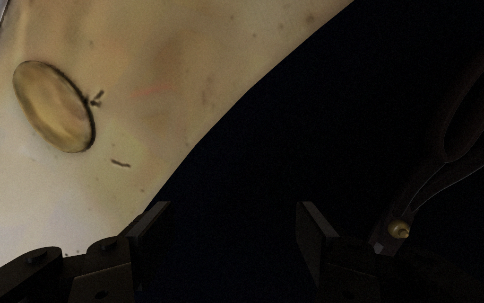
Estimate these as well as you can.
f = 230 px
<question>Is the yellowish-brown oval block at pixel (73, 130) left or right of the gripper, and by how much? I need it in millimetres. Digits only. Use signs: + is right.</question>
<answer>-130</answer>
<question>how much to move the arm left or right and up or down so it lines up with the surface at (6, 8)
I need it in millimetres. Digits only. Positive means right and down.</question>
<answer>-170, -131</answer>
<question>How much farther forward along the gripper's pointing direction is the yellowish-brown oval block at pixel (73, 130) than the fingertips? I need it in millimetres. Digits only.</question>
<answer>71</answer>
